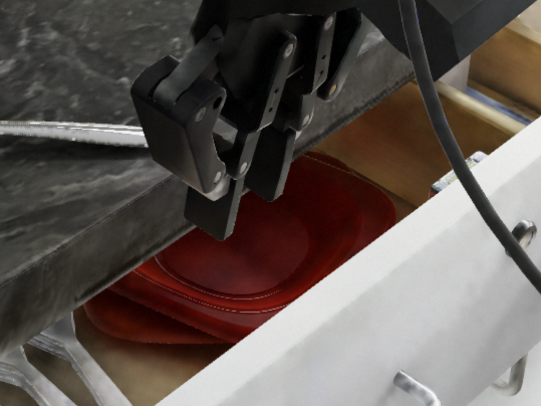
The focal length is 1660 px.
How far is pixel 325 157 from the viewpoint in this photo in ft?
3.194

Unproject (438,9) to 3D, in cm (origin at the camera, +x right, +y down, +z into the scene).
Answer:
(5.2, -5.9, 51.3)

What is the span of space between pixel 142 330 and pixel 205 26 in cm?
29.3

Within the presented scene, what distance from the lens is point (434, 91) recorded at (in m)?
0.392

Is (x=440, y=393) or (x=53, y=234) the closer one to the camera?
(x=53, y=234)

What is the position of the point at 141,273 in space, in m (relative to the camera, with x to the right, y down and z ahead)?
(-0.069, 0.037, 0.880)

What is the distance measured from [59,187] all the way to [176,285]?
175 millimetres

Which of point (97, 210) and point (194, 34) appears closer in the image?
point (194, 34)

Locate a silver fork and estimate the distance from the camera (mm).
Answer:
(90, 133), 742 mm

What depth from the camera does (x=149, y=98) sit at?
59.7cm

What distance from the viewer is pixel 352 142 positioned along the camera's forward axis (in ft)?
3.182

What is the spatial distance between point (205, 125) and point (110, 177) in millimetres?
136

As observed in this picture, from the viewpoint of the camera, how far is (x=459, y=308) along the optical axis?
2.766ft

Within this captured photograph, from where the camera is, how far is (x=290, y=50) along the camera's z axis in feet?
2.040

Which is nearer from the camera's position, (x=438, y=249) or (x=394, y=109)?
(x=438, y=249)

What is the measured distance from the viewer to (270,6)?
0.588 m

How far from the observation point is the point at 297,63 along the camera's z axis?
65.1 cm

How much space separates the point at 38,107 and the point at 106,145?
1.70 inches
